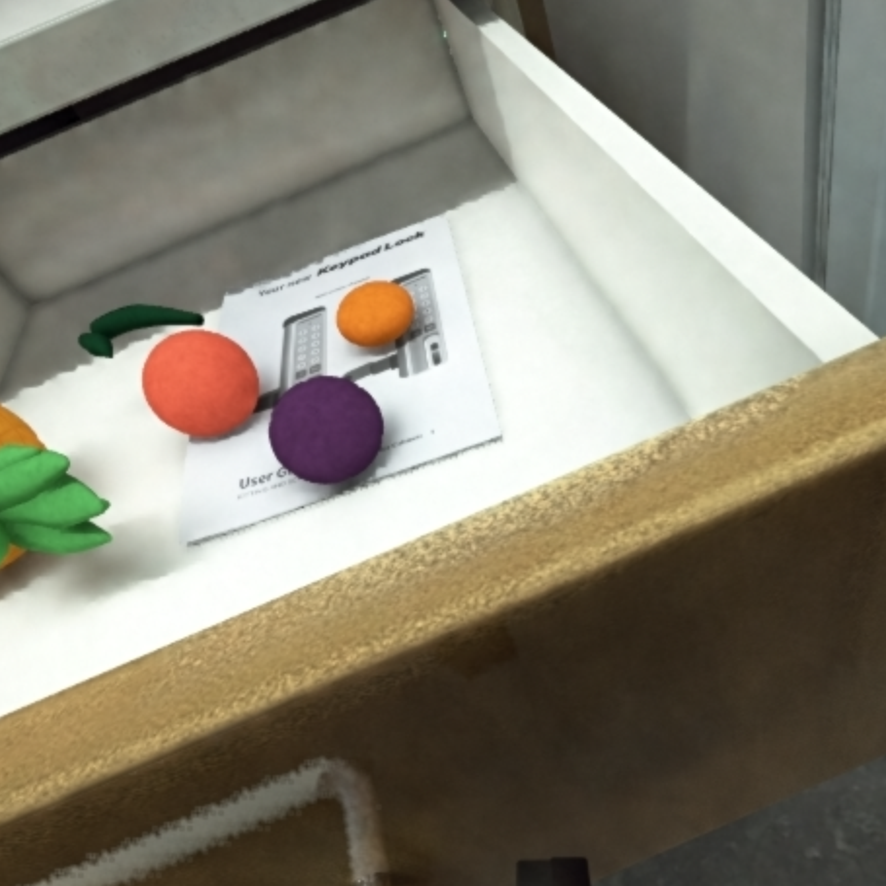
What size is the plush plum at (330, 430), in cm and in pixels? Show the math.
Real size ≈ 4.7 cm
Opposite edges: (268, 430), (383, 430)
Size in the image = 383 − 268 = 115 px
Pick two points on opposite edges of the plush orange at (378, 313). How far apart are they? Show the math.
Real size ≈ 3.9 cm
Opposite edges: (337, 313), (414, 313)
Size in the image = 414 − 337 = 77 px
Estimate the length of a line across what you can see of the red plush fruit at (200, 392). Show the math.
Real size ≈ 5.0 cm
Opposite edges: (200, 329), (200, 435)
Size in the image = 435 − 329 = 106 px
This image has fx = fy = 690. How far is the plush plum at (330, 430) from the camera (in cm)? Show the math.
Depth = focal length × real size ÷ size in the image = 690 × 4.7 ÷ 115 = 28.2 cm
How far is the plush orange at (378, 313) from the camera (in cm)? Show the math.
Depth = focal length × real size ÷ size in the image = 690 × 3.9 ÷ 77 = 34.9 cm
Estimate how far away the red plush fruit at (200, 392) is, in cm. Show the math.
Depth = focal length × real size ÷ size in the image = 690 × 5.0 ÷ 106 = 32.5 cm
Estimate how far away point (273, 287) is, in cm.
43.6
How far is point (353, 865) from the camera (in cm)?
14.1
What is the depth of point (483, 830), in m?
0.150
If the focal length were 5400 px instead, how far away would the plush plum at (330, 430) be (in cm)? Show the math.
Depth = focal length × real size ÷ size in the image = 5400 × 4.7 ÷ 115 = 220.7 cm
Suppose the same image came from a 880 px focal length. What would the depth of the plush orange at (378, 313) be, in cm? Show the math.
Depth = focal length × real size ÷ size in the image = 880 × 3.9 ÷ 77 = 44.6 cm
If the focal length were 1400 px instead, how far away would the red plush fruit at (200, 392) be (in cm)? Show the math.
Depth = focal length × real size ÷ size in the image = 1400 × 5.0 ÷ 106 = 66.0 cm
